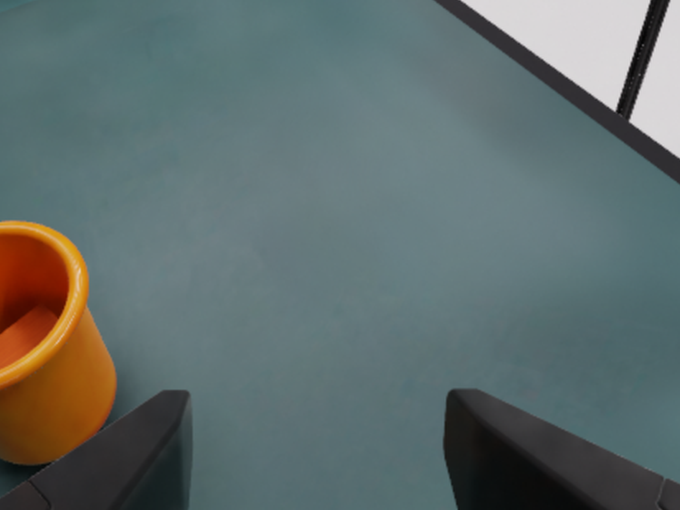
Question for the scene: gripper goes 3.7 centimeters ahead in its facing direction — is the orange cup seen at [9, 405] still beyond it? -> Yes
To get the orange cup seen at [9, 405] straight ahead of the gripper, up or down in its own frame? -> Down
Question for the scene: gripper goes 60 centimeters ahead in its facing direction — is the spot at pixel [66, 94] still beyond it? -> No
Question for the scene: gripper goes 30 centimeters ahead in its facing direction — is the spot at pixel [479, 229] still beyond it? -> No
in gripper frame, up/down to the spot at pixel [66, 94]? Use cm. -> Up: 2.5 centimeters
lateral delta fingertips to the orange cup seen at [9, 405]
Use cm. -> Left: 7.7 centimeters
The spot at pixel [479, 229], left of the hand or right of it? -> Right
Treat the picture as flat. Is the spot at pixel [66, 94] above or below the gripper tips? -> Above
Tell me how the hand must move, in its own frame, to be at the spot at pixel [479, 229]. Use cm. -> Right: 7.6 centimeters, down: 1.8 centimeters, forward: 18.3 centimeters
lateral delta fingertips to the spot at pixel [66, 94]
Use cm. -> Left: 10.2 centimeters
